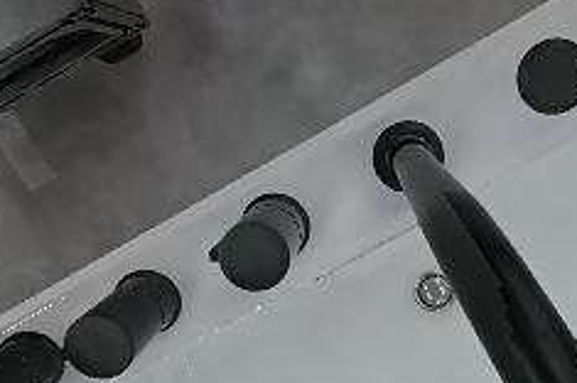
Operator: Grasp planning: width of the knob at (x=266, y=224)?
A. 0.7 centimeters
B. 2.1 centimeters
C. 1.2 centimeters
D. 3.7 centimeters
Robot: D. 3.7 centimeters
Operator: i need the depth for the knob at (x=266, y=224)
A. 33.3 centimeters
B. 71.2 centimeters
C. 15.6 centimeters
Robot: A. 33.3 centimeters
